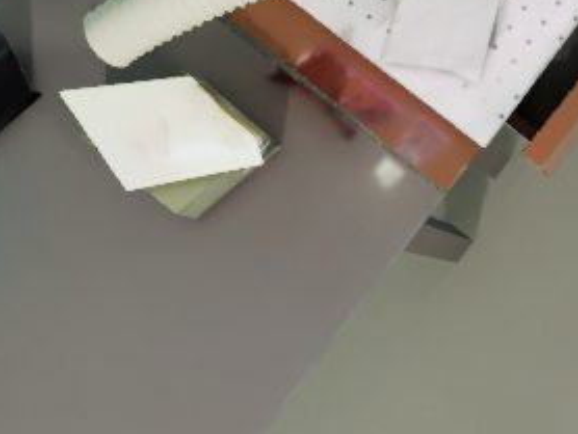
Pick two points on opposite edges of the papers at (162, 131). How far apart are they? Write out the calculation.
Actual size ≈ 10.6 cm
Endpoints: (152, 81), (172, 181)
Size in pixels = √((172 - 152)² + (181 - 81)²) = 102 px
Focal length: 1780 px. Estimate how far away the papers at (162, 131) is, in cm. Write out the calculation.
Depth = focal length × actual size / size in pixels = 1780 × 10.6 / 102 = 185.0 cm
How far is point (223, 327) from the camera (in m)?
1.89
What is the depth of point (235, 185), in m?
1.91
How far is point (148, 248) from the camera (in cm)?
191.0
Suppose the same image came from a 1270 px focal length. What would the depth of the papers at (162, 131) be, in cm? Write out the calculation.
Depth = focal length × actual size / size in pixels = 1270 × 10.6 / 102 = 132.0 cm
